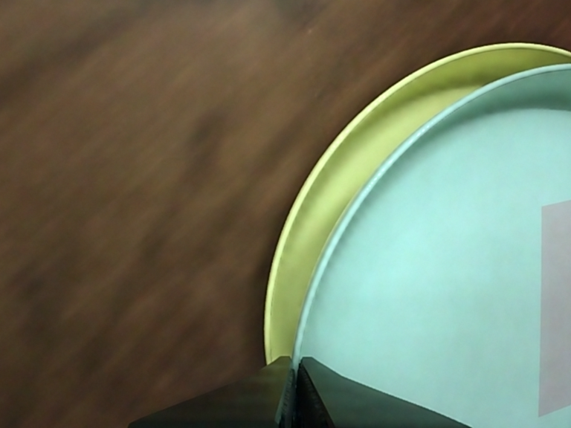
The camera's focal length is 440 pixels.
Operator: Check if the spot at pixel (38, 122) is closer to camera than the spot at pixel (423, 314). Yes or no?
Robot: Yes
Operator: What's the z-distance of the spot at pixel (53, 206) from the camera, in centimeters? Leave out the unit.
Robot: 13.8
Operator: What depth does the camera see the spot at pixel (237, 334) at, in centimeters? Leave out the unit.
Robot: 16.6
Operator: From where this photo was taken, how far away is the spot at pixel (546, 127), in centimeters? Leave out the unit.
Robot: 15.5
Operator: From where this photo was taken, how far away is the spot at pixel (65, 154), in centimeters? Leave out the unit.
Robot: 13.6
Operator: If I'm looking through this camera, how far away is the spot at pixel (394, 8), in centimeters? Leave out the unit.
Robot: 15.8
